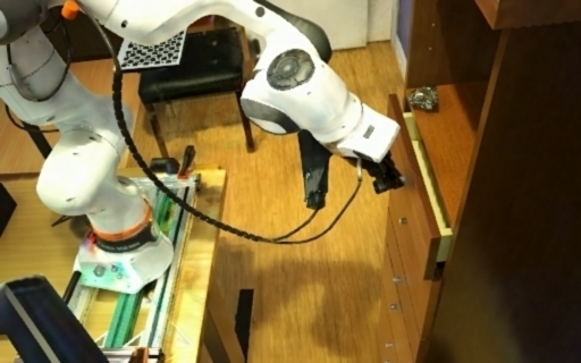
**Question:** Check which of the metal chain at (431, 93) and the chair at (216, 52) is farther from the camera.
**Answer:** The chair.

**Question:** Give the 3D distance separating the metal chain at (431, 93) and the chair at (216, 52). Answer in centimeters.
**Answer:** Approx. 152 centimetres.

**Question:** Range to the wooden drawer at (394, 253)? Answer in centimeters.
**Answer:** Approx. 125 centimetres.

**Question:** Depth check: which is nearer the camera, pixel (334, 115) or pixel (40, 263)?
**Answer:** Pixel (334, 115).

**Question:** the depth at pixel (268, 186)? Answer in centimeters.
**Answer:** Approx. 235 centimetres.

**Question:** What distance is pixel (521, 39) from the camera at? Answer in centimeters.
**Answer:** Approx. 51 centimetres.

**Question:** Tell me the distance from the camera to pixel (516, 230). Answer in centimeters.
**Answer:** Approx. 76 centimetres.

